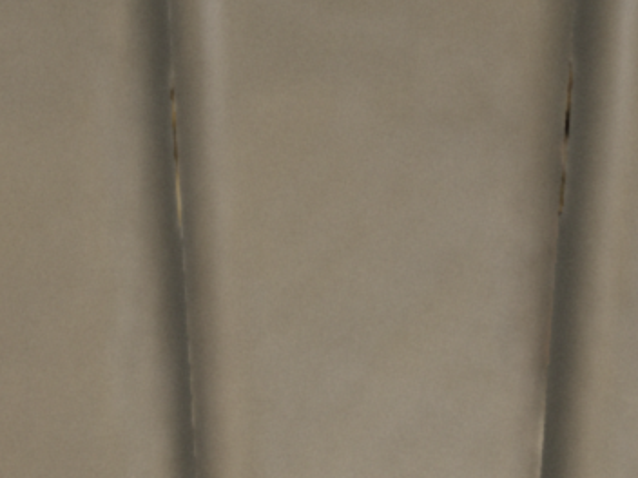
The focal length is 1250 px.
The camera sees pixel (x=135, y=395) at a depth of 2.4 inches.
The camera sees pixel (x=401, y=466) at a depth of 2.4 inches.
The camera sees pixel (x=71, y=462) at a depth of 2.4 inches.
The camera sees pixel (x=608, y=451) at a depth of 2.4 inches.
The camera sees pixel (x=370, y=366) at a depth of 2.3 inches.
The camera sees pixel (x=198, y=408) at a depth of 2.4 inches.
